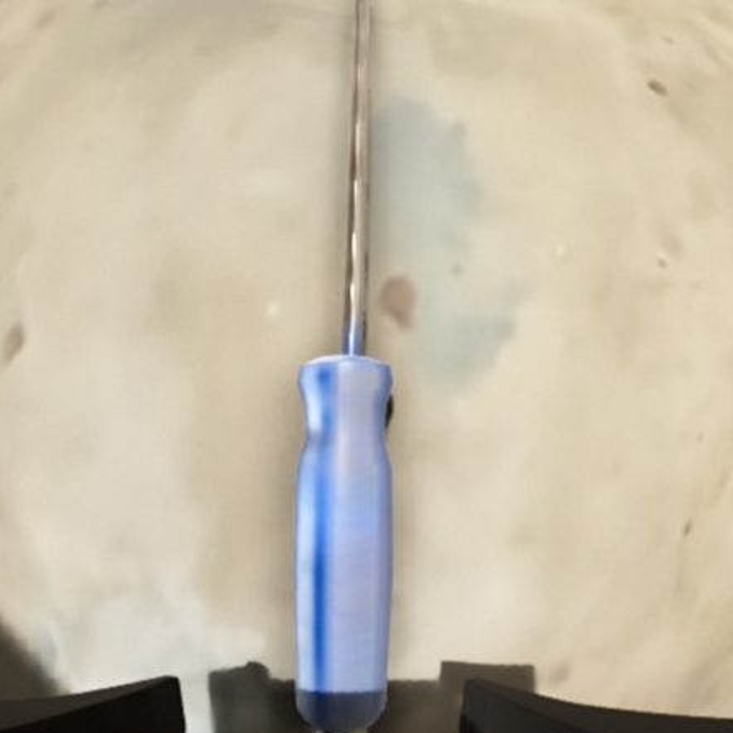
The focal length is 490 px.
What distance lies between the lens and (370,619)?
0.354ft

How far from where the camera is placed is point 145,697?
0.059m

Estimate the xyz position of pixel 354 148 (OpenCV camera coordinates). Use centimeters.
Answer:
(-0.3, -6.5, 13.8)

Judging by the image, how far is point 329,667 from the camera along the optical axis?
104 mm

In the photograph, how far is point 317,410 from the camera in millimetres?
117

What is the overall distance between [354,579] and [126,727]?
65 millimetres

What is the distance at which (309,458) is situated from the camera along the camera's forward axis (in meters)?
0.115

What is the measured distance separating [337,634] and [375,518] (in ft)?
0.099

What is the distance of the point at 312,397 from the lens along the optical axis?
0.385ft

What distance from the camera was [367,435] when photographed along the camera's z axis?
0.381 ft

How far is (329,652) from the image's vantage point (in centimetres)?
10.5

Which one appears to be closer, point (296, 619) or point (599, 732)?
point (599, 732)

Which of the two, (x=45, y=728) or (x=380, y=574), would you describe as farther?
(x=380, y=574)

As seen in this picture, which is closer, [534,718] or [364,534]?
[534,718]

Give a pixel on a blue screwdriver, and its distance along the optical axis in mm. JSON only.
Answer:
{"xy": [355, 687], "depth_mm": 104}

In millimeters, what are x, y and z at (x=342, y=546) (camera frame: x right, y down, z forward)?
(-5, 41, 108)

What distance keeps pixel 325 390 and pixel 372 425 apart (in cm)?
1.4

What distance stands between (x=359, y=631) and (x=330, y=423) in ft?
0.167
